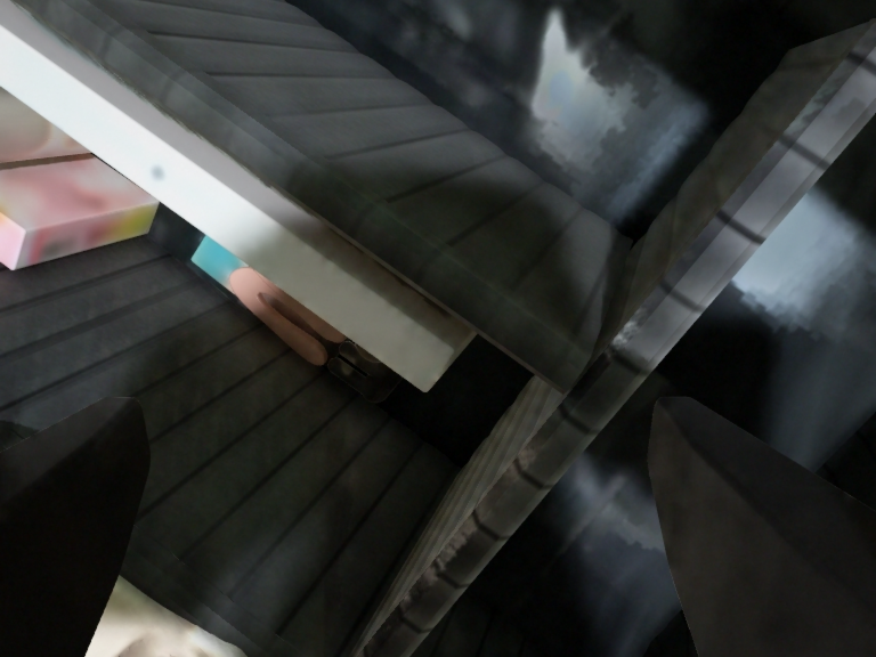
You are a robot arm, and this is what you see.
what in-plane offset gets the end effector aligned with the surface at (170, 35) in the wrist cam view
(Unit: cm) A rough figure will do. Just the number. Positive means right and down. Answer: [-5, -4]
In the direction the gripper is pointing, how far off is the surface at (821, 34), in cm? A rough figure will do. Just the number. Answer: 16
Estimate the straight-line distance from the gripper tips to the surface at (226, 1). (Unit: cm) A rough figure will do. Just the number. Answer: 17
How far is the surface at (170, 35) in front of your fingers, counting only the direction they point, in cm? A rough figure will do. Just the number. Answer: 10
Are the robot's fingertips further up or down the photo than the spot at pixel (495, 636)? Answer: up
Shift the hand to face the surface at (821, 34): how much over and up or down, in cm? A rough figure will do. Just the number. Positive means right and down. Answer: [12, -3]
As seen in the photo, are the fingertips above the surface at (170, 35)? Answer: no
